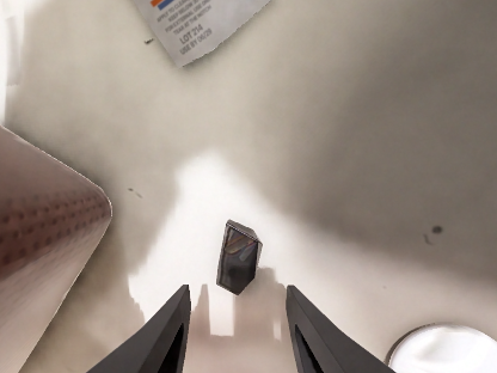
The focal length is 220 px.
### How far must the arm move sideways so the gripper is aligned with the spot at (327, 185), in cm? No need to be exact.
right 5 cm

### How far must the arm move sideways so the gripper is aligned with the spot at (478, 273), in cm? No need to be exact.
right 13 cm

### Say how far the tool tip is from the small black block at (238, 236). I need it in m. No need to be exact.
around 0.03 m

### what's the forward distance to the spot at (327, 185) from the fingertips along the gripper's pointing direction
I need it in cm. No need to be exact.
around 4 cm

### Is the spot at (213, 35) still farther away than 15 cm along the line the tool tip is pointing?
nope

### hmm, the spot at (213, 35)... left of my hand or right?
left

